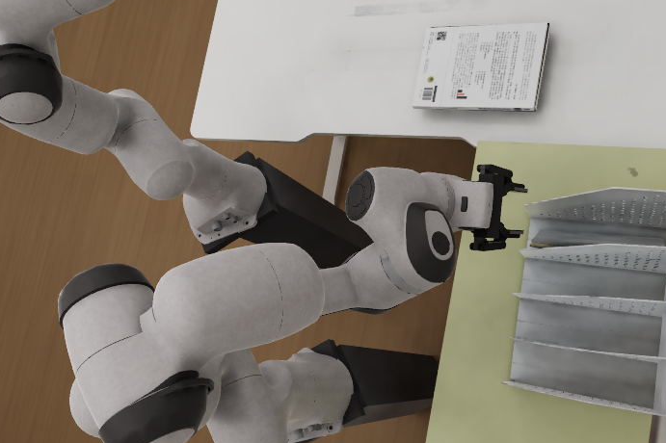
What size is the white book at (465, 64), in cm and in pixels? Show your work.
Actual span ≈ 25.5 cm
Endpoints: (419, 64), (540, 66)
Apparent span = √((540 − 419)² + (66 − 64)²) = 121 px
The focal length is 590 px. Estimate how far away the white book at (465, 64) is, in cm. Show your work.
Depth = focal length × actual span / apparent span = 590 × 25.5 / 121 = 124.3 cm
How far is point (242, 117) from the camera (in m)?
1.556
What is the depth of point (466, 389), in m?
1.194
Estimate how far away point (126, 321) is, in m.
0.603
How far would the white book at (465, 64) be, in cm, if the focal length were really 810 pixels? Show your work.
Depth = focal length × actual span / apparent span = 810 × 25.5 / 121 = 170.7 cm
